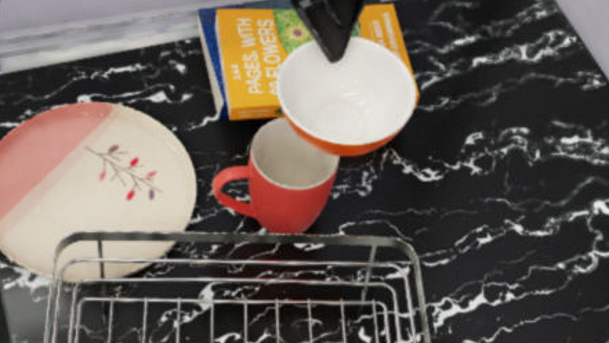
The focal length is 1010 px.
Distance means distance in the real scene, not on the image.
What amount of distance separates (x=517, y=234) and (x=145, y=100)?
412 mm

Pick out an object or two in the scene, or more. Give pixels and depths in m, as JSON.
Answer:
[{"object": "red-orange mug", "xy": [301, 197], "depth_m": 0.916}, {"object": "silver wire dish rack", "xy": [169, 234], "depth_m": 0.852}, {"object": "white bowl", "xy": [333, 97], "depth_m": 0.897}]

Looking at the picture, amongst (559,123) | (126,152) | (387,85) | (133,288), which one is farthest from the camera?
(559,123)

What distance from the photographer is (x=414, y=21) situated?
46.62 inches

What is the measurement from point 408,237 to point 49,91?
1.332ft

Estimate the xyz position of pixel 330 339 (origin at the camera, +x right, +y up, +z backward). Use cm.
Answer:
(2.4, -15.5, -93.7)

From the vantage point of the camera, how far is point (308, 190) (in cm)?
90.9

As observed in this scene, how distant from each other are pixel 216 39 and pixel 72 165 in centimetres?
20.7

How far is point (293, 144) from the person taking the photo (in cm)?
98.0

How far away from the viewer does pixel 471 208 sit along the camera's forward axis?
104.0cm

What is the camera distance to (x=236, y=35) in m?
1.061

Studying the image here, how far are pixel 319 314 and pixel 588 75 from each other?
45.3cm

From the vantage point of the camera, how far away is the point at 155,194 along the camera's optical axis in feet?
3.283

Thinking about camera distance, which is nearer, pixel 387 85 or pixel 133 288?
pixel 387 85

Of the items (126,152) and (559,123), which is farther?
(559,123)

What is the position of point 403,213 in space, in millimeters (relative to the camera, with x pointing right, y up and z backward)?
(101, -43, -1026)

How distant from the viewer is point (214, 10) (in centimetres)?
110.8

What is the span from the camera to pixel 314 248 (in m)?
0.991
